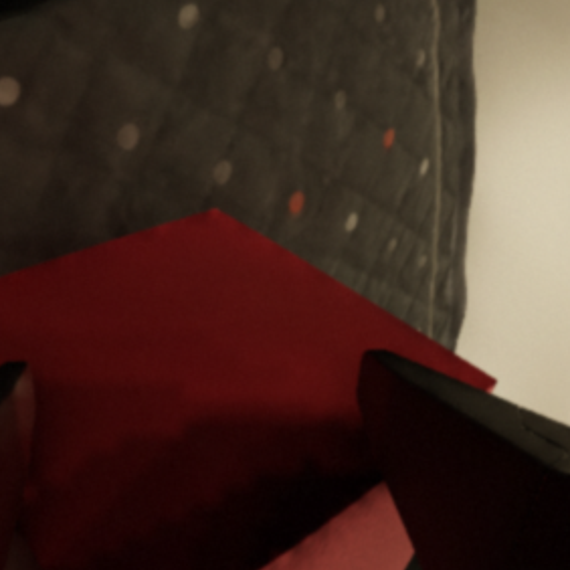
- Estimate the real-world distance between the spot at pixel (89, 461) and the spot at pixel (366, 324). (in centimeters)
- 7.2 cm or so.
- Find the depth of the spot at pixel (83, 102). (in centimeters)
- I'd say 17.0 cm.
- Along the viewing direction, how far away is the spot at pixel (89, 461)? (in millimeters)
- 95 mm.
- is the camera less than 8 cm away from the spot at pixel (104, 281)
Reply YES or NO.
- NO.
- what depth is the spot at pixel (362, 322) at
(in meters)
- Roughly 0.141 m.
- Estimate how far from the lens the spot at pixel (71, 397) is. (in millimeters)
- The camera is 108 mm from the spot at pixel (71, 397).
